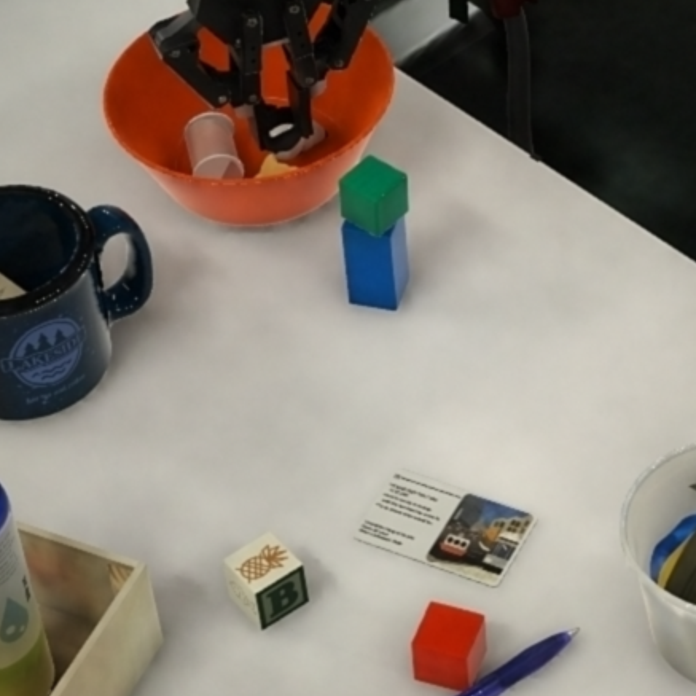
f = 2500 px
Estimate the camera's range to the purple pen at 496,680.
about 4.1 ft

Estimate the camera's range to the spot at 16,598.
about 4.0 ft

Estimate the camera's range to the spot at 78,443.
about 4.6 ft

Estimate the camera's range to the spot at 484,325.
about 4.7 ft

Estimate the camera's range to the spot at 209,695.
about 4.2 ft

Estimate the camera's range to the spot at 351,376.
about 4.7 ft

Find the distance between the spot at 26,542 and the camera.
about 4.2 ft

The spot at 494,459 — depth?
about 4.5 ft

